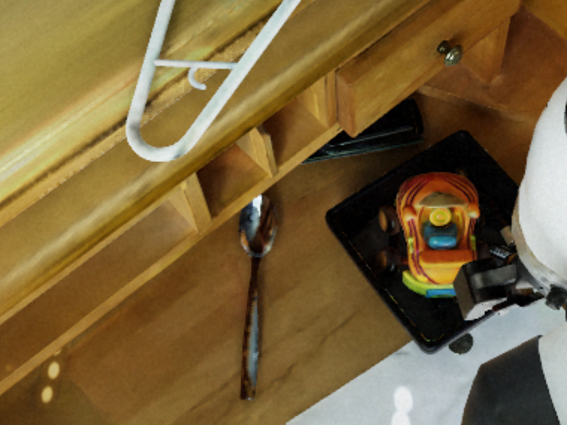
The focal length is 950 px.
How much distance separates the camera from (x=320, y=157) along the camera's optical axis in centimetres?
96.7

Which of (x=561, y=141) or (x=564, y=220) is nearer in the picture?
(x=561, y=141)

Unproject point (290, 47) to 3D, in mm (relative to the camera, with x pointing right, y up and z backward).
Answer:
(5, 105, -602)

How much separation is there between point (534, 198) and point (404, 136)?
1.887 ft

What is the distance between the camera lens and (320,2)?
1.996 feet

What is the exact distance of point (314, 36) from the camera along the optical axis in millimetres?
607

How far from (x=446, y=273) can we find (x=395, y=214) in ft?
0.270

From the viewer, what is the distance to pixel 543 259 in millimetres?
452

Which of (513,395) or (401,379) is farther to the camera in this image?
(401,379)

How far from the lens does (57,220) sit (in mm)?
563

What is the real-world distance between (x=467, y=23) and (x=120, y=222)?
1.261ft

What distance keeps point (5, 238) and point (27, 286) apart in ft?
0.100

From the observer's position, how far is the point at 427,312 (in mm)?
896

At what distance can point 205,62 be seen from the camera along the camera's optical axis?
523 millimetres

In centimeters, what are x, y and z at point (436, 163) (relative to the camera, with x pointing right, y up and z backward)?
(15.3, 4.9, -94.4)

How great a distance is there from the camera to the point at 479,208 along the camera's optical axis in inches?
35.65

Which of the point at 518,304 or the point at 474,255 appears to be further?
the point at 474,255
